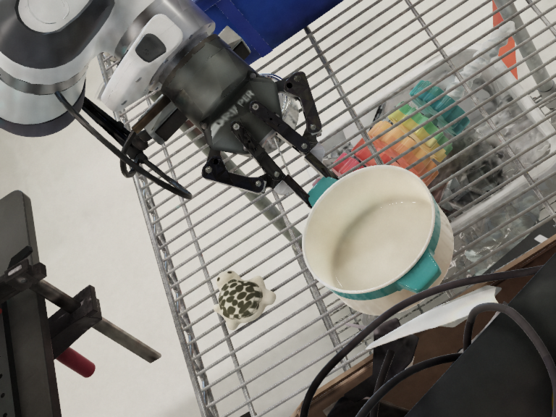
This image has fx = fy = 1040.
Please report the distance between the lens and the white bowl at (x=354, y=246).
969 mm.
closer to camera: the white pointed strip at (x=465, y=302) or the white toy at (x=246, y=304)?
The white pointed strip.
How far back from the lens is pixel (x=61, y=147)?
2578 mm.
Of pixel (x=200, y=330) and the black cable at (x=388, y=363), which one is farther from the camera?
Pixel (x=200, y=330).
